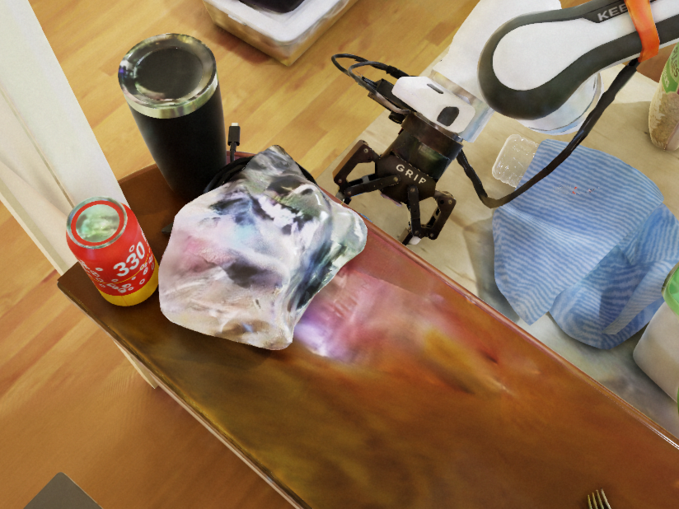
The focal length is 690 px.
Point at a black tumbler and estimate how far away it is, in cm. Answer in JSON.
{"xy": [175, 144], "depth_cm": 65.8}
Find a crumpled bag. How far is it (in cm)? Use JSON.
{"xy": [231, 253], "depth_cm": 65.1}
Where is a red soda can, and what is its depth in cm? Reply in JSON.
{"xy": [128, 277], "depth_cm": 65.3}
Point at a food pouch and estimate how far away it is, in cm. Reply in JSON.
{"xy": [668, 128], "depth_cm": 93.5}
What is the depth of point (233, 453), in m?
1.665
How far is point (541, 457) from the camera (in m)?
0.632
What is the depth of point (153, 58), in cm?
64.4
